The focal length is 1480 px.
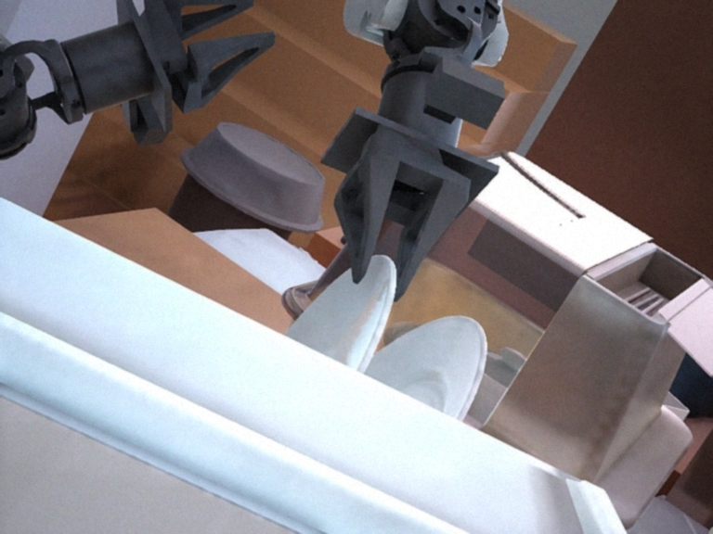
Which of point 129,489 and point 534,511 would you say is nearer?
point 129,489

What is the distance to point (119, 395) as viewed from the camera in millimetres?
516

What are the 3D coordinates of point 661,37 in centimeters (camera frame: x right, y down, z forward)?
(48.2, -36.3, 233.6)

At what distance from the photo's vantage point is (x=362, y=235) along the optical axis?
3.117ft

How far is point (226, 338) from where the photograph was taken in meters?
0.627

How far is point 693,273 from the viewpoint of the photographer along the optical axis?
4.159 ft

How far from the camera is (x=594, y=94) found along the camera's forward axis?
93.83 inches

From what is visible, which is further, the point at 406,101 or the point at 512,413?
the point at 512,413

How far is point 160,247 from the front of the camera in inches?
59.39

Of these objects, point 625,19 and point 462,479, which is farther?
point 625,19

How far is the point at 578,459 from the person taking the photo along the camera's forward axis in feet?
3.380

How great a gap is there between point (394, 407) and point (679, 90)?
1783 mm

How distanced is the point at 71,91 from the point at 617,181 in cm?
144.8

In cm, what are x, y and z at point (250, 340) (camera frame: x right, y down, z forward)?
(-4.6, 3.2, 63.9)

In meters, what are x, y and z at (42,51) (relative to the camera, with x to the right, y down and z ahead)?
(-0.228, -0.156, 1.070)

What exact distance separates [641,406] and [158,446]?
2.173 feet

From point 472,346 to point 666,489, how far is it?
1.183m

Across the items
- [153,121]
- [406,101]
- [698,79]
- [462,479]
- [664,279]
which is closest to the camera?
[462,479]

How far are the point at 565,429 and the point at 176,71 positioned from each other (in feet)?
1.275

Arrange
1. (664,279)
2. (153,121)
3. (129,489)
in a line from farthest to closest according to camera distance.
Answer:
(664,279) → (153,121) → (129,489)

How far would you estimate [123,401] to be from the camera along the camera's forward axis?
0.517 meters

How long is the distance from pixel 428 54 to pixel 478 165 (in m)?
0.084

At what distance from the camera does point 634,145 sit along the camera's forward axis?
2368mm
